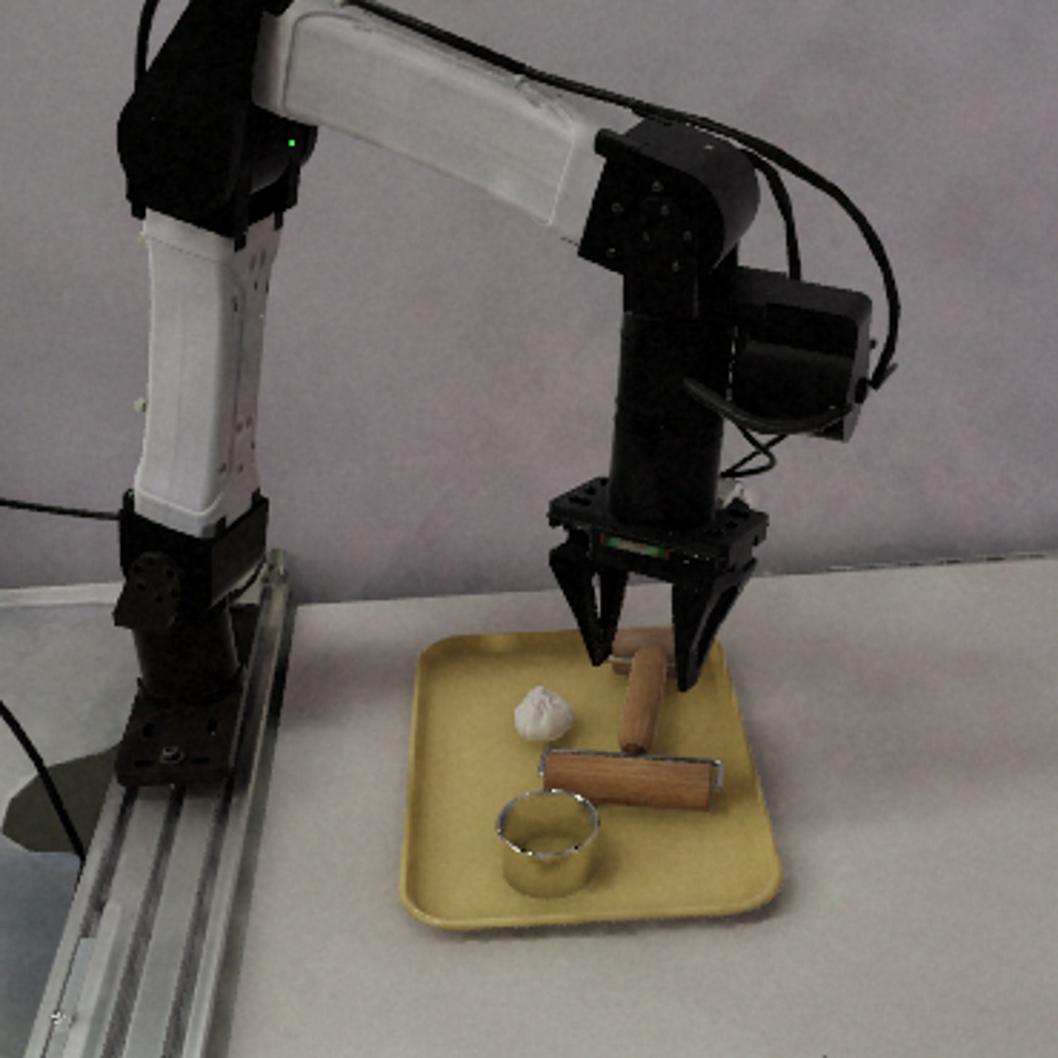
Can I get the width of the round ring cutter?
Options: 10.6 inches | 2.2 inches | 23.1 inches | 4.8 inches

2.2 inches

